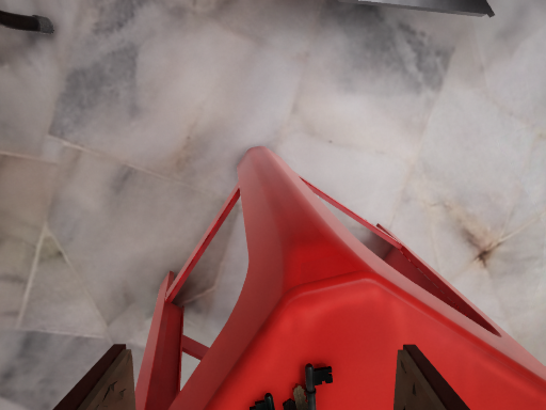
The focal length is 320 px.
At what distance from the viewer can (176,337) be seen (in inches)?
20.77

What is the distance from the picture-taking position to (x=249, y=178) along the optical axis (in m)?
0.43

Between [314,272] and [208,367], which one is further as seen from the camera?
[208,367]

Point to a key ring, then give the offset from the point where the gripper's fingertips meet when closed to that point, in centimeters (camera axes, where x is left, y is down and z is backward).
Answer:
[314,379], offset (-2.5, 4.4, -8.2)

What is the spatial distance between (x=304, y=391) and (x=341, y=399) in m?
0.02

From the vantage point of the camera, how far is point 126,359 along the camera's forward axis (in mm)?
89

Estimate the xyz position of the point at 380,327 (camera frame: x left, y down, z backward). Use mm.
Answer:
(-60, 69, -181)

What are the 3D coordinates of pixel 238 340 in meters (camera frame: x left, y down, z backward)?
(0.021, 0.082, -0.194)

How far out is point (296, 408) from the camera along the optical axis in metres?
0.18

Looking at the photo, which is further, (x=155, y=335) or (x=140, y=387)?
(x=155, y=335)

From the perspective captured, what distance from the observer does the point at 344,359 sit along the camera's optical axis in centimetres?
18.2

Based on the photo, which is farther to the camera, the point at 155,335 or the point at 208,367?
the point at 155,335

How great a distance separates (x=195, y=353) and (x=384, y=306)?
418mm

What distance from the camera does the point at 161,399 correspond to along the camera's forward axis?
1.273ft

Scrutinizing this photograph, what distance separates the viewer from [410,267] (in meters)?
0.57

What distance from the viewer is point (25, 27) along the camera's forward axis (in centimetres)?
46.9

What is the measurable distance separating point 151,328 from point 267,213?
295mm

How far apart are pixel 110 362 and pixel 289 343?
11.1 centimetres
